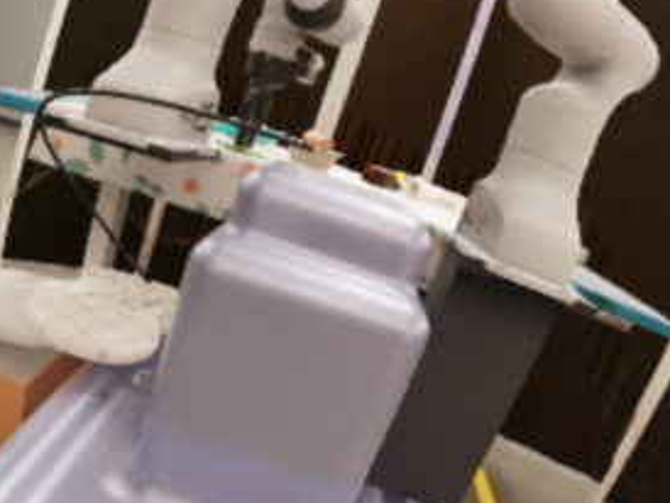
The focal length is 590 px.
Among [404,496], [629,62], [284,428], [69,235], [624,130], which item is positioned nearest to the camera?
[284,428]

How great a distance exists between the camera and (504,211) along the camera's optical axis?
2.110 feet

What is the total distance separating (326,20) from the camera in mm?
849

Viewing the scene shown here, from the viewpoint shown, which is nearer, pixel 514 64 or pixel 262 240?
pixel 262 240

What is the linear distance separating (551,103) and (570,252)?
18.5 cm

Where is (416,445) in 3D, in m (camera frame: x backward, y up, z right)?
(-0.734, -0.252, 0.110)

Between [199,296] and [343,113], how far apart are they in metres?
1.41

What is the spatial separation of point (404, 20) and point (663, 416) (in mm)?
1516

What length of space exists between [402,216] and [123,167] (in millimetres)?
533

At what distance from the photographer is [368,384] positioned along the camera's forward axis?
556 mm

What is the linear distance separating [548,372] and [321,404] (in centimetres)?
140.8

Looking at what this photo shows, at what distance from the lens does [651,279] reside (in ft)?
5.37

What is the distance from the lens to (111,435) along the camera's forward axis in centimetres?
68.2

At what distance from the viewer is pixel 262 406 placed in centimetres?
56.1

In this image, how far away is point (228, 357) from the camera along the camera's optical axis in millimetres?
552

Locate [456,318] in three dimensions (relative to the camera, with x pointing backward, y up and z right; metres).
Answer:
(-0.701, -0.080, 0.148)

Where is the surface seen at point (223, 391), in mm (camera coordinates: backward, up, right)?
(-559, -138, -109)

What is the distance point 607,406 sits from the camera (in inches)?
66.93

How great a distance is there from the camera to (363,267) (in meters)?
0.58

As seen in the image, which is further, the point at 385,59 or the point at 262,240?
the point at 385,59

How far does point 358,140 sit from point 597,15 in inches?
52.65

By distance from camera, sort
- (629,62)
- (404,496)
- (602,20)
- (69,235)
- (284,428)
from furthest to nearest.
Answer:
(69,235) → (404,496) → (629,62) → (602,20) → (284,428)

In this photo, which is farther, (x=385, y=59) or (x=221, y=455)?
(x=385, y=59)
